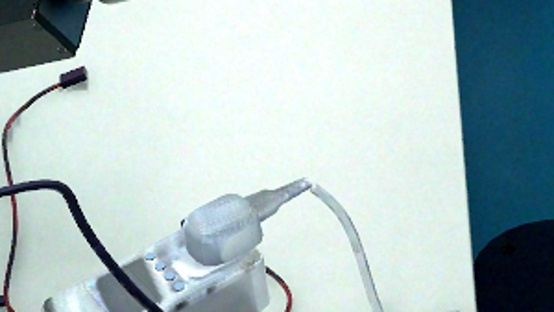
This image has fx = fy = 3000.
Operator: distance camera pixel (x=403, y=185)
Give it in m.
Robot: Estimated at 1.84 m.
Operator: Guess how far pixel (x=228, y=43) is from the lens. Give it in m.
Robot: Around 1.96 m.
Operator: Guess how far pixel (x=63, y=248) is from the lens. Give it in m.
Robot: Around 1.83 m.
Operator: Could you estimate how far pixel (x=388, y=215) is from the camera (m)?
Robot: Maybe 1.82 m.
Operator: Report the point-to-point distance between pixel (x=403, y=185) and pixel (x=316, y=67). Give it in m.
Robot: About 0.13 m.
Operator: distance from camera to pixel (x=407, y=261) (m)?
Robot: Maybe 1.79 m.
